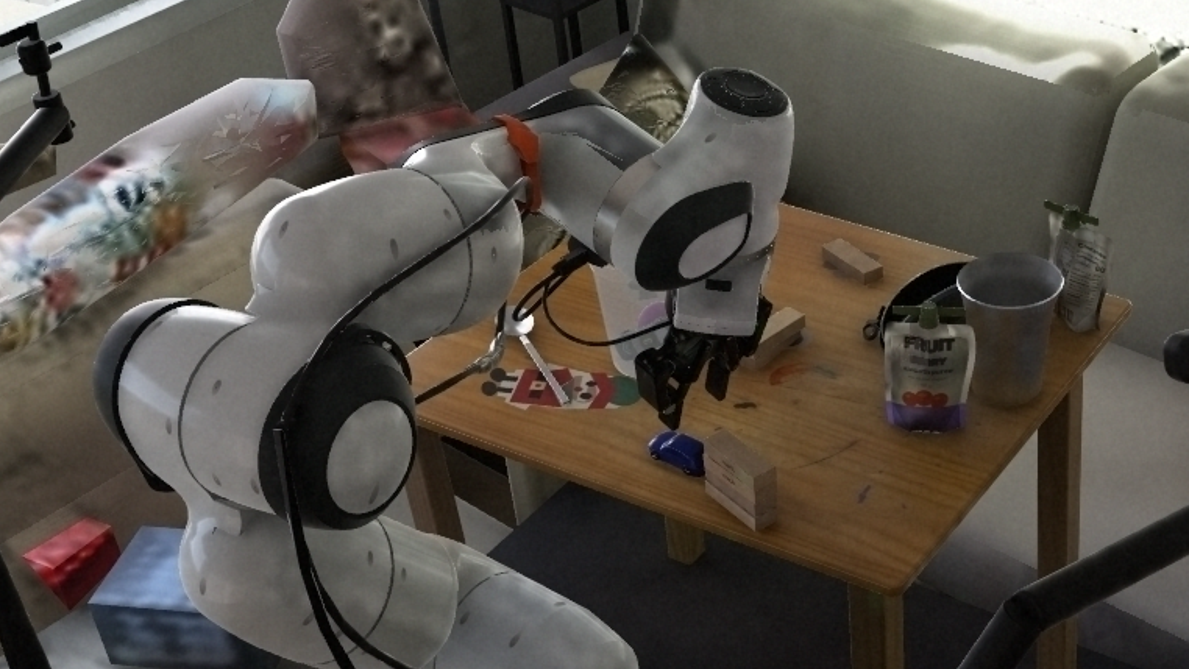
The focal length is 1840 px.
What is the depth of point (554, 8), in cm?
324.3
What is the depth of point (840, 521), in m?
1.626
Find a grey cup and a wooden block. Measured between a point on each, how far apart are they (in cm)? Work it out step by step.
Grey cup: pixel (1029, 290), depth ≈ 172.8 cm
Wooden block: pixel (740, 459), depth ≈ 161.3 cm
Gap in the image plane ≈ 32.0 cm
Depth gap = 172.8 - 161.3 = 11.5 cm
Total distance = √(gap in the image plane² + depth gap²) = √(32.0² + 11.5²) = 34.0 cm
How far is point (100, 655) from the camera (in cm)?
247.7
